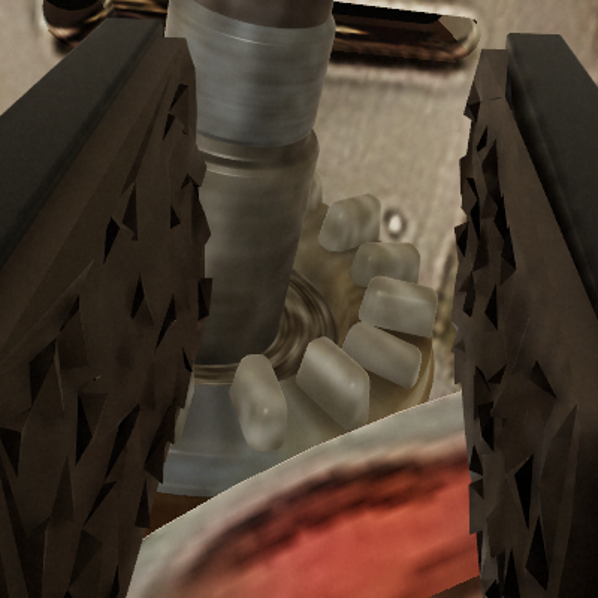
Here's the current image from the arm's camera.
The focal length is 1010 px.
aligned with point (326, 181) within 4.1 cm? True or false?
False.
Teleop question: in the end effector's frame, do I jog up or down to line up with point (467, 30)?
Down.
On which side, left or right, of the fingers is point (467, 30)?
Right.
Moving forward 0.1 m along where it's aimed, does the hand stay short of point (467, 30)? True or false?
True.
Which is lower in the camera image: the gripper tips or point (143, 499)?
Point (143, 499).
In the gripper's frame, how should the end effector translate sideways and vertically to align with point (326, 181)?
0.5 in to the left and 3.2 in down.
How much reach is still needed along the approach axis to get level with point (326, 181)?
7.2 in.
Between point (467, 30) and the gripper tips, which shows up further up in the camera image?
Point (467, 30).
